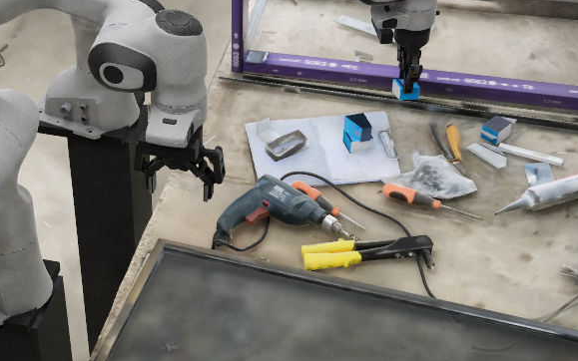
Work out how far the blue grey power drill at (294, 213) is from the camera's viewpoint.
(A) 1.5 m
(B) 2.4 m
B
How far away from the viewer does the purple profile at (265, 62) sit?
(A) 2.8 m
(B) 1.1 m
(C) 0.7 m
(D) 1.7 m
A
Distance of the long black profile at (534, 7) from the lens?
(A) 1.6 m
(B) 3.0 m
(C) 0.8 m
B
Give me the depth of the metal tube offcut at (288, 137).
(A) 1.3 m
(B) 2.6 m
B
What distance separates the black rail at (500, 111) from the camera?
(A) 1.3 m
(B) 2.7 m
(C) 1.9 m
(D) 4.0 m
B
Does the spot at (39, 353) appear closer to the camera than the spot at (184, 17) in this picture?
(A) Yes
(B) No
B
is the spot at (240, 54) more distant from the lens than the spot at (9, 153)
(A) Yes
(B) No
A
